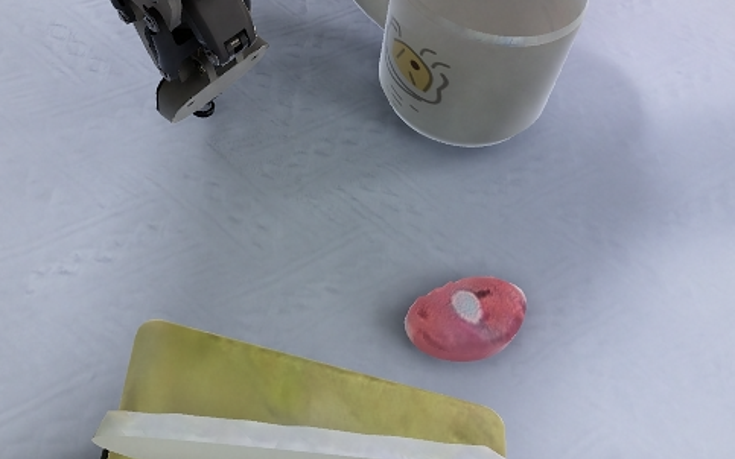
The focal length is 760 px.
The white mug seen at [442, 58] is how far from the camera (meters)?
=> 0.376m
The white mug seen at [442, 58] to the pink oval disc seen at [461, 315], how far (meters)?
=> 0.127m
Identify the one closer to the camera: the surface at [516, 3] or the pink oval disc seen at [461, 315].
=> The pink oval disc seen at [461, 315]
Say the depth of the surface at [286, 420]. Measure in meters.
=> 0.244m
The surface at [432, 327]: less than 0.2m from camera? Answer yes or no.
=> No
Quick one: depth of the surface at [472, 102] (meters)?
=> 0.395m
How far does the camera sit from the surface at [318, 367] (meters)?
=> 0.258m
